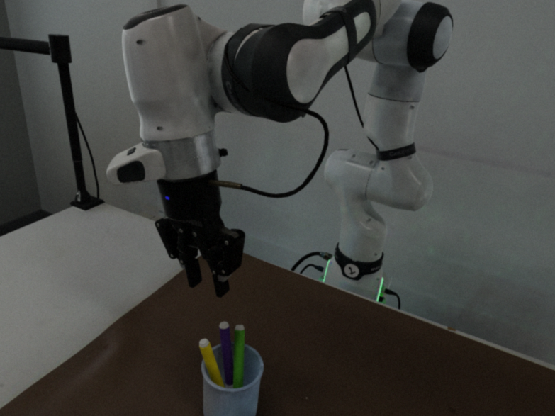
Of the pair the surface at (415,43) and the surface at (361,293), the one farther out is the surface at (361,293).
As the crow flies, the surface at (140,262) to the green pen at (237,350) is 45 cm.
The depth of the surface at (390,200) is 88 cm.
